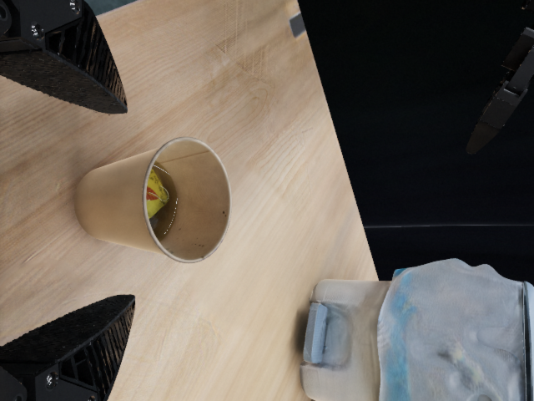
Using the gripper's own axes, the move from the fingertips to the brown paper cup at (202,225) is 1.2 cm right, 1.6 cm down and 7.6 cm forward.
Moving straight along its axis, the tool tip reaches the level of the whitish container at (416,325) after 25.6 cm.
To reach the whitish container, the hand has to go right.
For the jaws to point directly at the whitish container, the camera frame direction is down.
